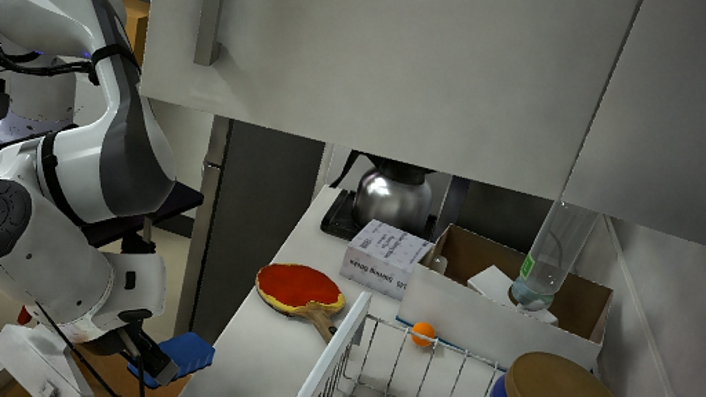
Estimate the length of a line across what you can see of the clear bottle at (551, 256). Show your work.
Real size ≈ 6.6 cm
Edge pixels: (532, 246), (570, 266)
Size in pixels = √((570 - 532)² + (266 - 246)²) = 43 px
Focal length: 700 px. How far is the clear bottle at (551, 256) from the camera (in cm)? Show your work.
Depth = focal length × real size / size in pixels = 700 × 6.6 / 43 = 107.4 cm
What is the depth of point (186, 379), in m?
1.082
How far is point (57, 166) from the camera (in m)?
0.658
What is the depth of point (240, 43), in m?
0.524
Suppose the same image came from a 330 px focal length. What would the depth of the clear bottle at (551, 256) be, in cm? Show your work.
Depth = focal length × real size / size in pixels = 330 × 6.6 / 43 = 50.7 cm
